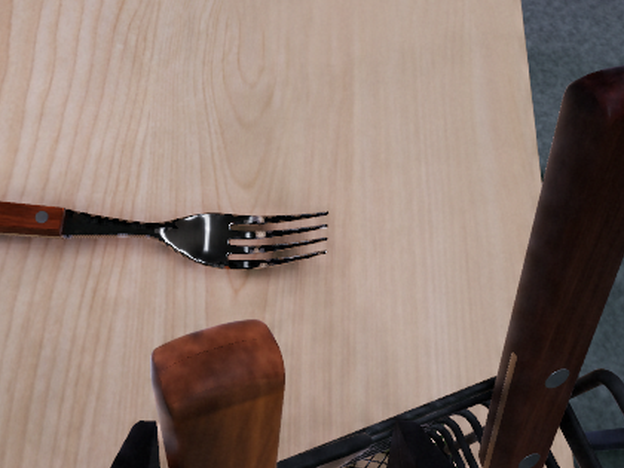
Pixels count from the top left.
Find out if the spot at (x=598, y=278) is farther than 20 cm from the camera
No
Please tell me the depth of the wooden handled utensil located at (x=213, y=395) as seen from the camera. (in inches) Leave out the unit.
3.4
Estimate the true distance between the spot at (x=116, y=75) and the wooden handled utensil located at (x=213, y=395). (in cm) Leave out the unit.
27.5
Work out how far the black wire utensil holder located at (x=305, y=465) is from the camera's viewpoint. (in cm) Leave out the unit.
13.6
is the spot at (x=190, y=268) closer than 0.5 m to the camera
Yes
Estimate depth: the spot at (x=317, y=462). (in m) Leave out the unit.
0.136
